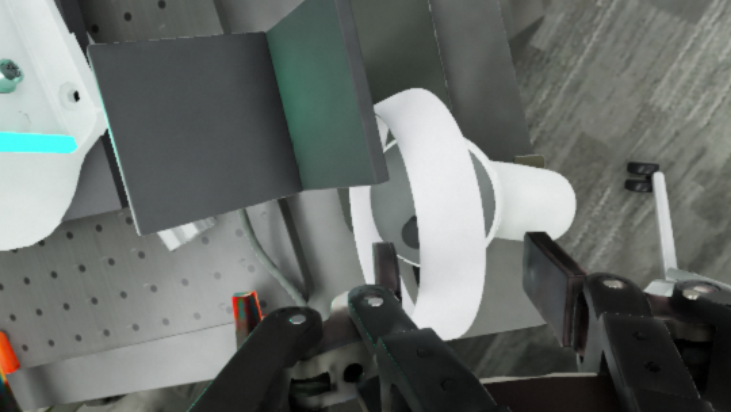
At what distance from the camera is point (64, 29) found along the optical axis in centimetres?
29.1

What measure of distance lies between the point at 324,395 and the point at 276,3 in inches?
10.25

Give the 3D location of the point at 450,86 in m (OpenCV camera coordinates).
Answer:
(0.050, -0.071, 0.296)

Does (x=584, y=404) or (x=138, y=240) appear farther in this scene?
(x=138, y=240)

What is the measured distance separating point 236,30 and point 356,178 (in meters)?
0.205

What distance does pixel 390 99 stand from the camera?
19.0 cm

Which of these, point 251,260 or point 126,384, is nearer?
point 251,260

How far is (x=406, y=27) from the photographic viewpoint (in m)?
0.290

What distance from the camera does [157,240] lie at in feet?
1.138

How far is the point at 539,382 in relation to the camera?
96 mm

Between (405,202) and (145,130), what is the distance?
4.64 inches

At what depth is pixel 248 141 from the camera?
0.186 meters

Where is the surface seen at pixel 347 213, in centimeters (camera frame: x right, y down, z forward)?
(-1.1, 0.5, 32.1)

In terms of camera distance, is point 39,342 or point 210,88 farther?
point 39,342

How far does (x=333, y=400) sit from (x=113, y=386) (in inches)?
13.73

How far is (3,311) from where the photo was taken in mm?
392

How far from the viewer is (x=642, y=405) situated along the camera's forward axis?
0.079m
